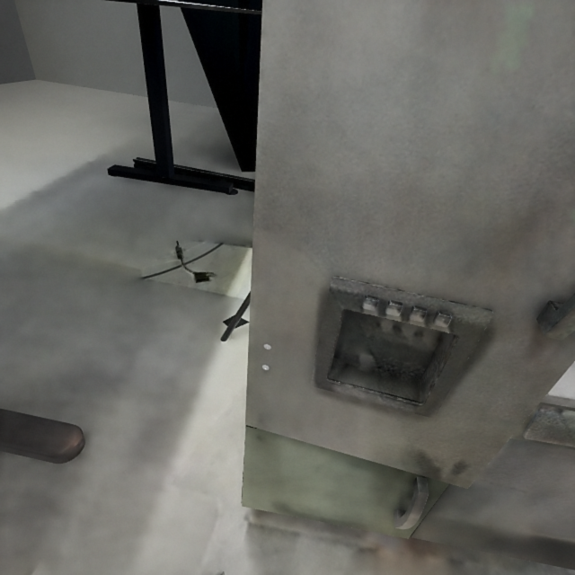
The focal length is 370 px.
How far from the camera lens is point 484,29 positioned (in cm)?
17.9

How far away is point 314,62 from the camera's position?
0.205 metres

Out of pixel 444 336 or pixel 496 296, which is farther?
pixel 444 336

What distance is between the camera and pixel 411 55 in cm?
19.2

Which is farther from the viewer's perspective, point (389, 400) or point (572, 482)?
point (572, 482)

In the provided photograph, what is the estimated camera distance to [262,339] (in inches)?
13.44

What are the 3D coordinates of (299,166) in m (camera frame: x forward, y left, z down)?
(0.240, -0.008, -0.079)

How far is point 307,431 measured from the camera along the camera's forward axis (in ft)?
1.338

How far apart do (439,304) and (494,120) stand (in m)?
0.125

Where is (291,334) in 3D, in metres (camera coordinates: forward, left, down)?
(0.329, -0.004, 0.042)

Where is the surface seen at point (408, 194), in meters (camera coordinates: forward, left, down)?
(0.234, -0.077, -0.059)

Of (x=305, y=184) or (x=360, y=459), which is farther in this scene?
(x=360, y=459)

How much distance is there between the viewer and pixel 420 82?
198 millimetres

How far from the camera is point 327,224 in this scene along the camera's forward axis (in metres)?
0.259

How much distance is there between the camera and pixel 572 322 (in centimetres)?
22.9

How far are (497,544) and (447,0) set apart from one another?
2.142ft

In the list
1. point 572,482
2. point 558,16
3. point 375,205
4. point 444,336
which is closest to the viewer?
point 558,16

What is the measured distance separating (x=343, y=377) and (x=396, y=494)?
23.7cm

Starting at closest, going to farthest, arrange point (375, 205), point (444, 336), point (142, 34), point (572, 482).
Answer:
point (375, 205) < point (444, 336) < point (572, 482) < point (142, 34)

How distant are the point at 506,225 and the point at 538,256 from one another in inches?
1.22

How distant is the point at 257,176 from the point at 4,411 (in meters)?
0.764

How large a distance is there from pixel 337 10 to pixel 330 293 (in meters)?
0.179

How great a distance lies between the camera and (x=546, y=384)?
290 mm
